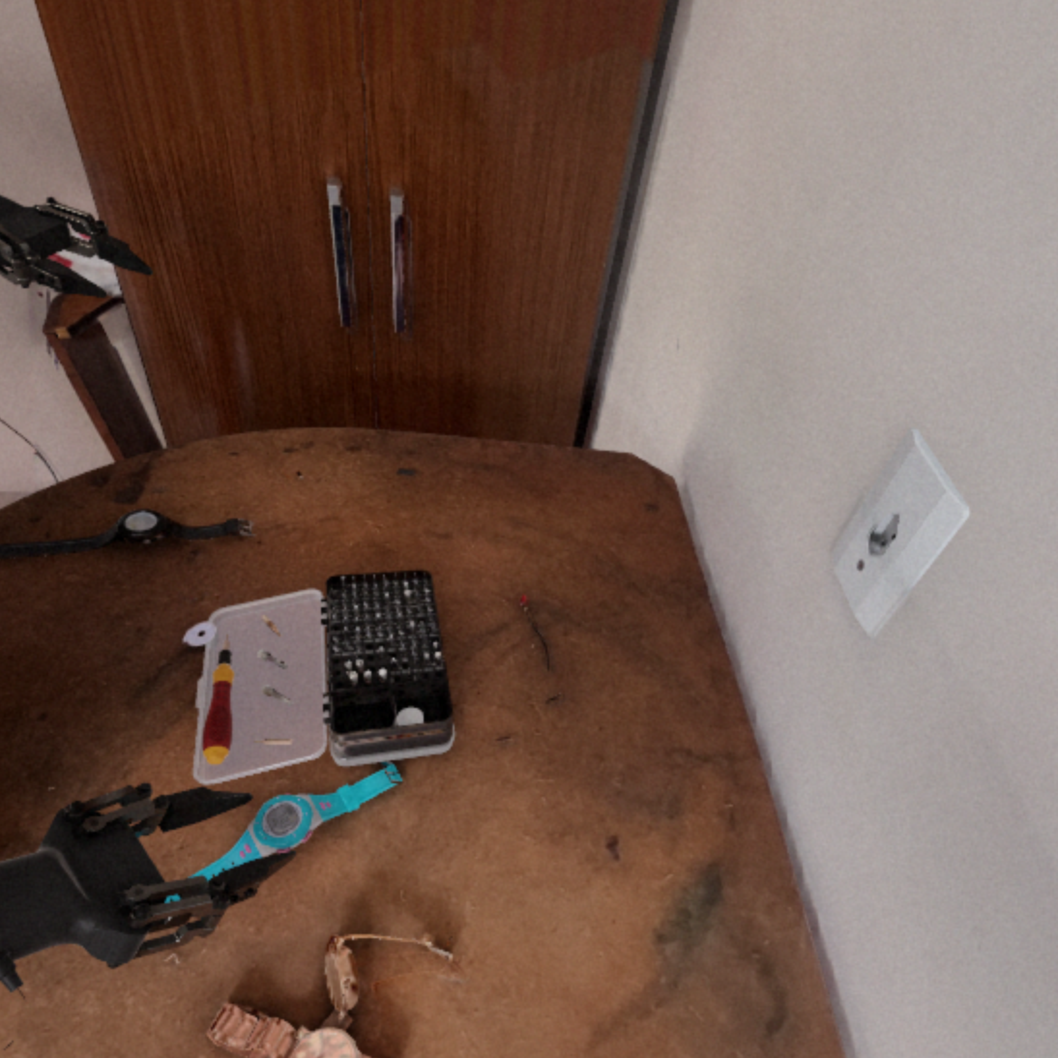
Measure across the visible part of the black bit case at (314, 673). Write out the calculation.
True size ≈ 19.8 cm
Edges: (197, 689), (444, 657)
Apparent size = √((444 - 197)² + (689 - 657)²) = 249 px
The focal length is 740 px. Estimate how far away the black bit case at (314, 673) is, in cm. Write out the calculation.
Depth = focal length × true size / apparent size = 740 × 19.8 / 249 = 58.8 cm
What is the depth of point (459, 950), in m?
0.509
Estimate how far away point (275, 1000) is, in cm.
47.0
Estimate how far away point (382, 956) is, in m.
0.498
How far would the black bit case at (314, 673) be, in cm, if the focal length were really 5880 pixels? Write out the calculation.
Depth = focal length × true size / apparent size = 5880 × 19.8 / 249 = 467.6 cm
